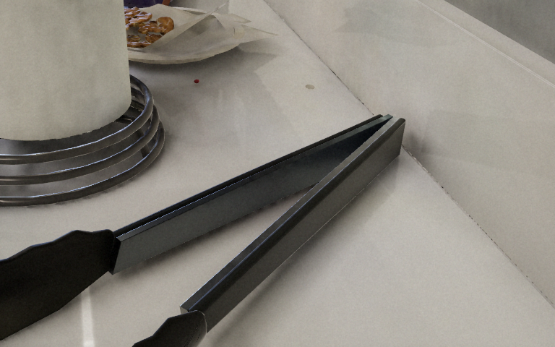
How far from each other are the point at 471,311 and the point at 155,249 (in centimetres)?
16.4

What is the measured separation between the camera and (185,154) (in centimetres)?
45.2

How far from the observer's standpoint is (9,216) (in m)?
0.38

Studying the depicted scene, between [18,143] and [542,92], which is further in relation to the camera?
[18,143]

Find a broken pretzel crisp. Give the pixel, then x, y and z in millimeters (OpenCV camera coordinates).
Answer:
[144, 30], at (-126, -136, 619)

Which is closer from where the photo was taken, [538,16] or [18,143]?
[538,16]

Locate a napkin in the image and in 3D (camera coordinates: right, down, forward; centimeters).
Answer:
(207, 32), at (-6.8, -13.8, 64.0)

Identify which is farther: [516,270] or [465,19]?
[465,19]

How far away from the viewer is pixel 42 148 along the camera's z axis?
451 mm

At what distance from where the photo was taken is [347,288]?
33.8 cm

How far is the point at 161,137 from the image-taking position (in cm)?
46.0

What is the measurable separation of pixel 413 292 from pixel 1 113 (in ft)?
0.83

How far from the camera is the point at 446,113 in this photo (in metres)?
0.41

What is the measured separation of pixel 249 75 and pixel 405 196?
21.9cm

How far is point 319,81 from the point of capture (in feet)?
1.89

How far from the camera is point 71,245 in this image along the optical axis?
31.2 cm

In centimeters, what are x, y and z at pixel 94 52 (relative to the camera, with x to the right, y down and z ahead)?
(-10.8, -7.1, 38.4)

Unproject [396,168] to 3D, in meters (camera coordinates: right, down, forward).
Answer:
(0.082, -0.003, 0.448)

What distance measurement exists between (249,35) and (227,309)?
386mm
